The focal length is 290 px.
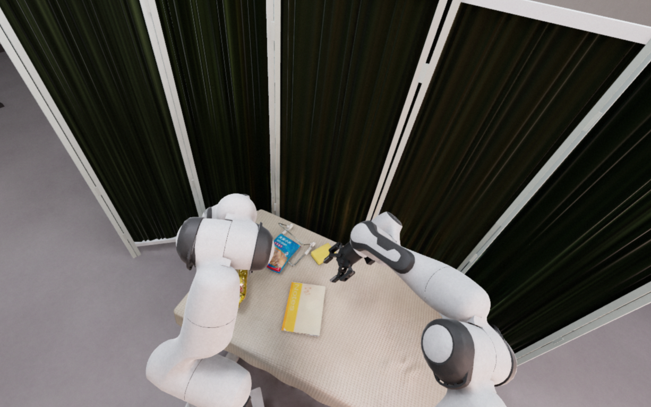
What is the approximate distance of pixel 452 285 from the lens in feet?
2.10

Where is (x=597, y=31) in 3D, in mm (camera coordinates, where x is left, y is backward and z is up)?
(-679, -737, 432)

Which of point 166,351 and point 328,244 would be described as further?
point 328,244

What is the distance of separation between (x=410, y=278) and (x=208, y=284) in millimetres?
467

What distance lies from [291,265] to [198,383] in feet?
2.34

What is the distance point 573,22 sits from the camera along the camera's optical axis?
74.3 centimetres

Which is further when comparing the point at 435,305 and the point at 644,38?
the point at 644,38

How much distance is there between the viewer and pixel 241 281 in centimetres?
118.1

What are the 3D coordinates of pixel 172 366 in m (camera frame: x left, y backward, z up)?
(0.337, -0.630, -0.355)

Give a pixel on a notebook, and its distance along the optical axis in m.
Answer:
(311,304), 1.206 m

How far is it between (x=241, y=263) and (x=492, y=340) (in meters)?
0.54

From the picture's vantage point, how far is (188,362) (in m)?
0.63

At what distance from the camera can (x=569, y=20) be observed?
744 millimetres

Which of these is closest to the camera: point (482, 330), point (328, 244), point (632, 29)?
point (482, 330)

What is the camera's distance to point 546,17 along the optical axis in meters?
0.76

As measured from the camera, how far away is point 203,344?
23.65 inches

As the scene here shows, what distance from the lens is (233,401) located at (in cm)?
63.7

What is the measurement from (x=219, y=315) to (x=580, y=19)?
3.623ft
